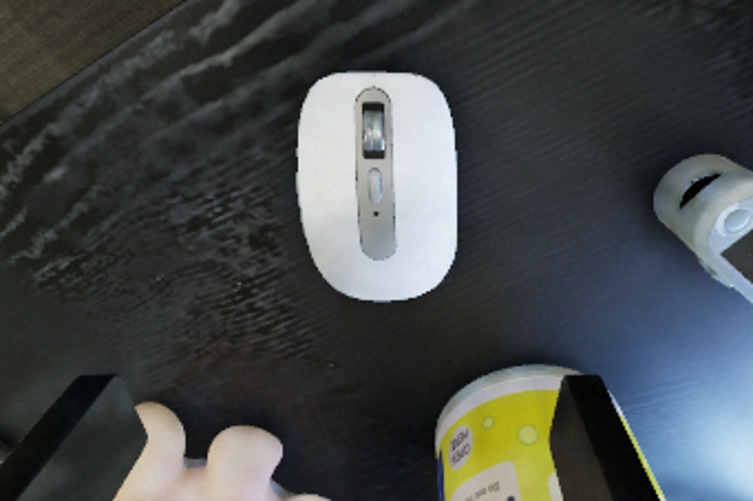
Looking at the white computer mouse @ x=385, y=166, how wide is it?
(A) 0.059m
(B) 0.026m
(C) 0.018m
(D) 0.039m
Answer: (A)
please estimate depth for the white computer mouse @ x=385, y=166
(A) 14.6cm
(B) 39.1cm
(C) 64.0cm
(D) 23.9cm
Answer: (A)
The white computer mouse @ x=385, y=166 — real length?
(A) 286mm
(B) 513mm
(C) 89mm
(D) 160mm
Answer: (C)
